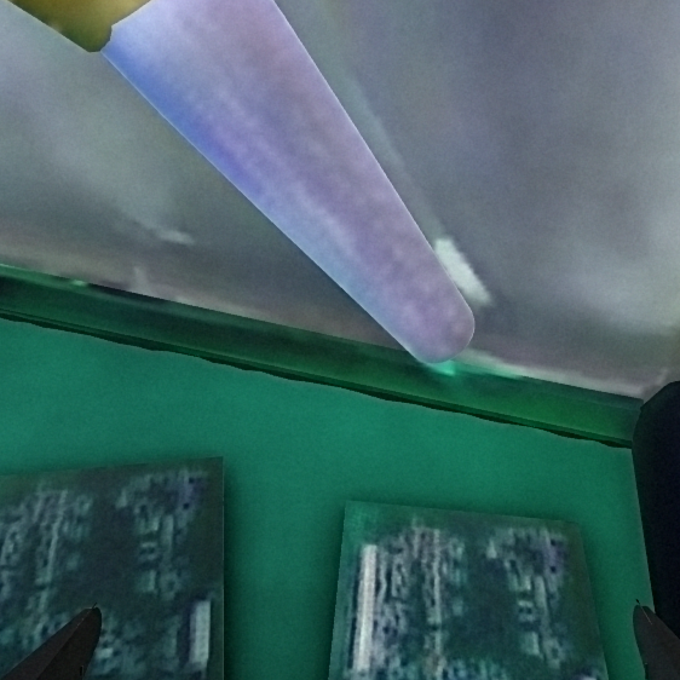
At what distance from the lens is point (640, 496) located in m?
0.31

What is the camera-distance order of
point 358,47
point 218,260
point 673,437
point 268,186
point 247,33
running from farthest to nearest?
point 218,260 → point 673,437 → point 358,47 → point 268,186 → point 247,33

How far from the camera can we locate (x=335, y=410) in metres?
0.34

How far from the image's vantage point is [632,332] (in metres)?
0.33

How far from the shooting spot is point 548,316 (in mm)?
331

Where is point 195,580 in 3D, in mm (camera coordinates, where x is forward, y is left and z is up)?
(262, 52, -88)

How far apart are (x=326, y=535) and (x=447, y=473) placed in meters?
0.06

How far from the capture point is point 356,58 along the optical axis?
27.6cm

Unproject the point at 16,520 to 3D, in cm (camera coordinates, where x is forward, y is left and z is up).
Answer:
(27.6, 12.2, -6.8)

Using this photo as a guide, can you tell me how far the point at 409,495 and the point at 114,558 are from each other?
0.12 m

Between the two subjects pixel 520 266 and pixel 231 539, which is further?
pixel 520 266

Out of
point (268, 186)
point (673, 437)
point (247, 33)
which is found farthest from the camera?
point (673, 437)

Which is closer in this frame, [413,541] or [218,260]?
[413,541]

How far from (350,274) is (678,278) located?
0.574 feet

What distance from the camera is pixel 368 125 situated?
292 mm

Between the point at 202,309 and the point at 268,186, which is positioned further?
the point at 202,309

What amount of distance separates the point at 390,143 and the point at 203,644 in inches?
8.20

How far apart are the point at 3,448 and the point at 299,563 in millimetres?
140

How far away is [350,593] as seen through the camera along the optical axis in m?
0.26

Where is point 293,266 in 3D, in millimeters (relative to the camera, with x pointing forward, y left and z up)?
(345, 23, 37)

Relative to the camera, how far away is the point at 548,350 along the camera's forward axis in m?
0.34

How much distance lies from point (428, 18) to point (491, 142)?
0.187 feet

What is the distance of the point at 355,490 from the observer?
1.012 feet
